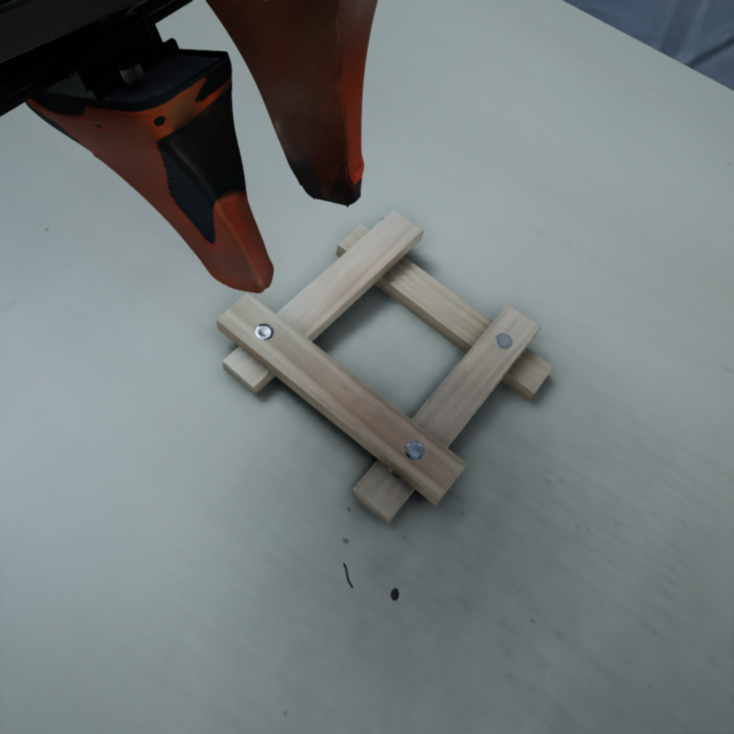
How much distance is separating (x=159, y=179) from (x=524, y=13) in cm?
37.6

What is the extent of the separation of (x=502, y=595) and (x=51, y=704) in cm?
15.2

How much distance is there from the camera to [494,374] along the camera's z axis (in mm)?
289

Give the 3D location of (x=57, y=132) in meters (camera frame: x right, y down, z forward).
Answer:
(-0.147, -0.111, 0.335)

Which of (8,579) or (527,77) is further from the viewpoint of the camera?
(527,77)

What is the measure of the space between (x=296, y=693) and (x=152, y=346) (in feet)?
0.465

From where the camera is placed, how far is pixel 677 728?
242 millimetres

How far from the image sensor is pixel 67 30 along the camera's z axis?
133 millimetres

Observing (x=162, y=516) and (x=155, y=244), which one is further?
(x=155, y=244)

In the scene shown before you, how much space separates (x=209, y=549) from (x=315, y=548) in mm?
37

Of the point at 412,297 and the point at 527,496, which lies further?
the point at 412,297

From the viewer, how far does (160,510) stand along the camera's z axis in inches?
9.84

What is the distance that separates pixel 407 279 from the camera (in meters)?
0.316

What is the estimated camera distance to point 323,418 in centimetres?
28.1

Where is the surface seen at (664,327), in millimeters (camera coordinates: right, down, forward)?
(143, -19, 339)

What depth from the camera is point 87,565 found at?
0.774 feet

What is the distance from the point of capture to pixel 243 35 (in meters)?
0.205

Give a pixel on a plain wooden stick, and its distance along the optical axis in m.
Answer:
(345, 291), 0.299 m
